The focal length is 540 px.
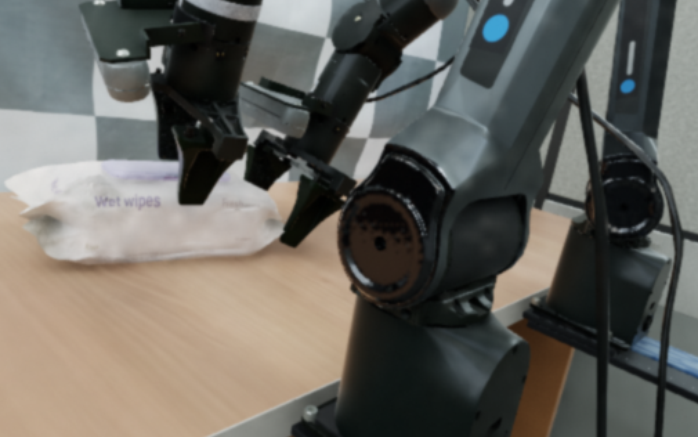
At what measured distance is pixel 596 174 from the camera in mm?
276

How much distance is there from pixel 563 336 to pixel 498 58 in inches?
14.45

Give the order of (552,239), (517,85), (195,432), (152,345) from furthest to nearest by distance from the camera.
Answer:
(552,239) → (152,345) → (195,432) → (517,85)

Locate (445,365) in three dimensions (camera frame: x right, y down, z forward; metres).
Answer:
(0.046, 0.069, 0.259)

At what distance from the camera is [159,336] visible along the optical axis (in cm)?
36.5

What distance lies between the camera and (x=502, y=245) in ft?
0.914

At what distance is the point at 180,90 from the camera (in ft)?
1.348

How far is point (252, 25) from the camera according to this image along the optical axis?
402 millimetres

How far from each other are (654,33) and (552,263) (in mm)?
318

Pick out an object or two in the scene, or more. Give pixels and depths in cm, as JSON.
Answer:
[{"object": "white wet wipes pack", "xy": [87, 208], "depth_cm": 43.4}]

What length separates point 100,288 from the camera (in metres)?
0.416

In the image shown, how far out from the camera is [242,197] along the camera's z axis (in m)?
0.509

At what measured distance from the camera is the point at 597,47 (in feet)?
3.099

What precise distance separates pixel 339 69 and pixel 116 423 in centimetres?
39.6

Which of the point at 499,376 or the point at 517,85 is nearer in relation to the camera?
the point at 517,85

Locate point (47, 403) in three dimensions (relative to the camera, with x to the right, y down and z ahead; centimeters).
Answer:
(-15.5, 9.4, 28.5)

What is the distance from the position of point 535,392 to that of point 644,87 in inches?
27.39

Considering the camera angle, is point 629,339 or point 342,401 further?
point 629,339
